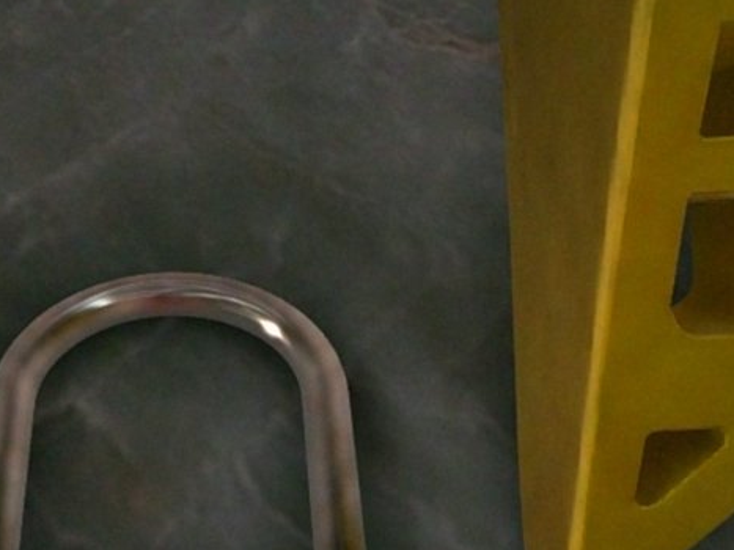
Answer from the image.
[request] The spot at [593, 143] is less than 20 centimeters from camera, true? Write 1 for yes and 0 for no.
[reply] 1
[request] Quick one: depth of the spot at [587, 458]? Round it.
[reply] 10 centimeters.
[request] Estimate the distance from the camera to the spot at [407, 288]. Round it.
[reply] 15 centimeters.
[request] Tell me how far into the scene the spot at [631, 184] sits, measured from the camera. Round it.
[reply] 10 centimeters.
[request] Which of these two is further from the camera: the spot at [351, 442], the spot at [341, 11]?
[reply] The spot at [341, 11].
